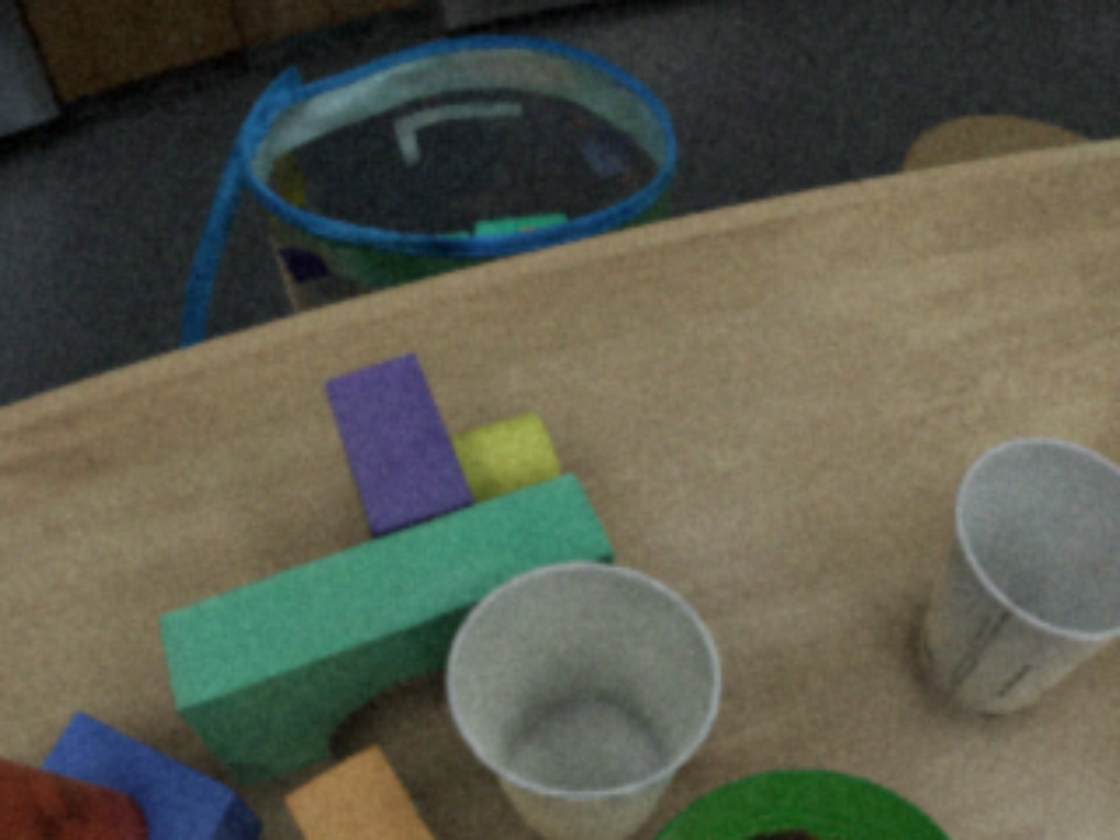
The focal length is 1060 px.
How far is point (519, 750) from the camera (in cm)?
38.2
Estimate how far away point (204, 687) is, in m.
0.331
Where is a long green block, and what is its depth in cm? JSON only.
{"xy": [299, 649], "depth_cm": 33.5}
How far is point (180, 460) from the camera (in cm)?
47.9
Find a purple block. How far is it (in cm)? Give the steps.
Position in the image: (404, 411)
Endpoints: (346, 461), (444, 428)
Size in pixels = sqrt((444 - 346)^2 + (461 - 428)^2) = 103 px
Actual size ≈ 3.7 cm
Depth = focal length * actual size / size in pixels = 1060 * 3.7 / 103 = 38.1 cm
